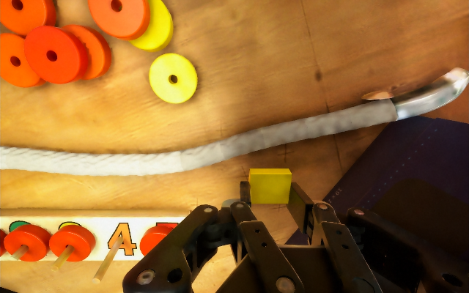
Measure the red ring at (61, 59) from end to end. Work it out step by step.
True size ≈ 3.6 cm
Edges: (55, 27), (55, 83)
Size in pixels = 83 - 27 = 56 px
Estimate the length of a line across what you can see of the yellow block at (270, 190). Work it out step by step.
True size ≈ 2.8 cm
Edges: (270, 168), (270, 203)
Size in pixels = 203 - 168 = 35 px
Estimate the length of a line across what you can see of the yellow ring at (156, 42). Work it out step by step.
True size ≈ 3.3 cm
Edges: (144, 50), (165, 6)
Size in pixels = sqrt((165 - 144)^2 + (50 - 6)^2) = 49 px
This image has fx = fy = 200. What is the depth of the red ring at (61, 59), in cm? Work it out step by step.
Distance = focal length * true size / size in pixels = 200 * 3.6 / 56 = 12.9 cm
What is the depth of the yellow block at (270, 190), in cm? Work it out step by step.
Distance = focal length * true size / size in pixels = 200 * 2.8 / 35 = 16.0 cm
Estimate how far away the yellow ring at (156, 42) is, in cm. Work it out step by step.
Distance = focal length * true size / size in pixels = 200 * 3.3 / 49 = 13.5 cm
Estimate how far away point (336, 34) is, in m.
0.154
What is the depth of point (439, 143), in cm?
13.2
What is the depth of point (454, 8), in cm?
15.1
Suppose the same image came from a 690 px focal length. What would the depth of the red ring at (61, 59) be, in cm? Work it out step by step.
Distance = focal length * true size / size in pixels = 690 * 3.6 / 56 = 44.4 cm
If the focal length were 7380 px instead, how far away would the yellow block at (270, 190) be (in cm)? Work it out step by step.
Distance = focal length * true size / size in pixels = 7380 * 2.8 / 35 = 590.4 cm
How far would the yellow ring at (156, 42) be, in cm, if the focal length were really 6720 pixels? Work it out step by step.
Distance = focal length * true size / size in pixels = 6720 * 3.3 / 49 = 452.6 cm
